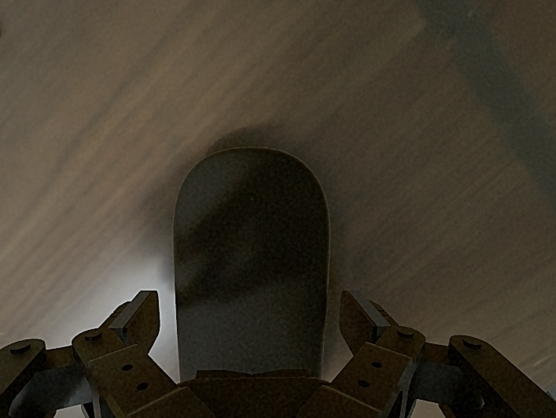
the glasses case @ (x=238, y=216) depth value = 12 cm
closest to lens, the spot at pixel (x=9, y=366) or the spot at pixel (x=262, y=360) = the spot at pixel (x=9, y=366)
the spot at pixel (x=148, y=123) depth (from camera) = 15 cm
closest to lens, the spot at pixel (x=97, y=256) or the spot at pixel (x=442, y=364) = the spot at pixel (x=442, y=364)
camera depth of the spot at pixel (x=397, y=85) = 16 cm
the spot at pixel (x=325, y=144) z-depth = 16 cm
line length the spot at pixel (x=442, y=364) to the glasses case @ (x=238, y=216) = 9 cm
